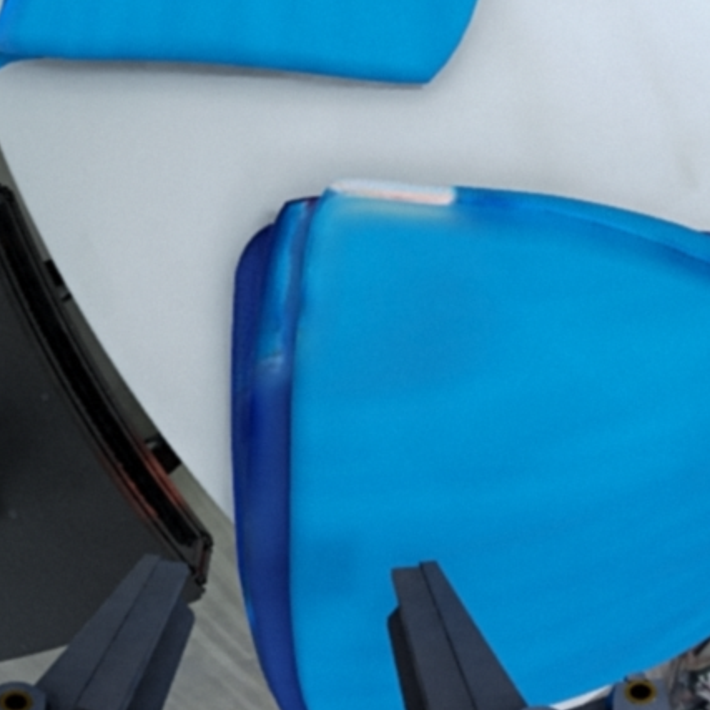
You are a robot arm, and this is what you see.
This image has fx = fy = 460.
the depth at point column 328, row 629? 14.7 centimeters
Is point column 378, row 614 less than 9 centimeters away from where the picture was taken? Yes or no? no
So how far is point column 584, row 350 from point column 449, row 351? 4.9 centimeters
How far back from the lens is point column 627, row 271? 14.3 centimeters
